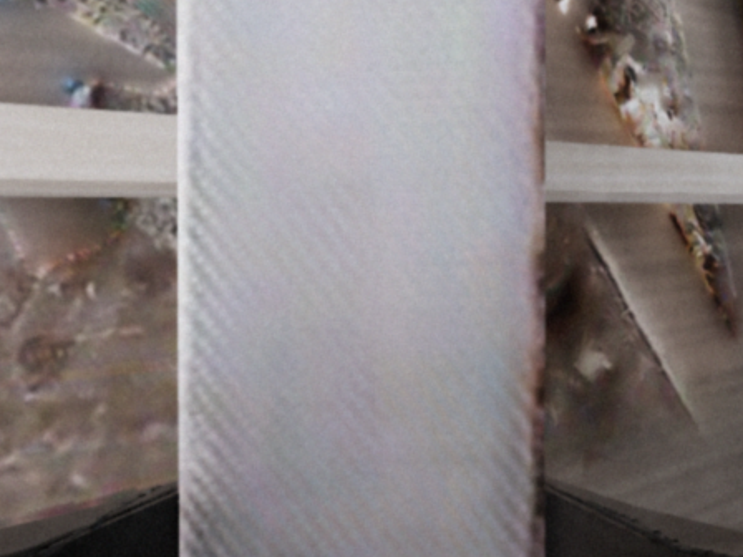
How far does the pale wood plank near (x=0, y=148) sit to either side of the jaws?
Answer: 11.6 centimeters left.
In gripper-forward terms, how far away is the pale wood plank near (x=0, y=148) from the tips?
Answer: 12.0 centimeters more.
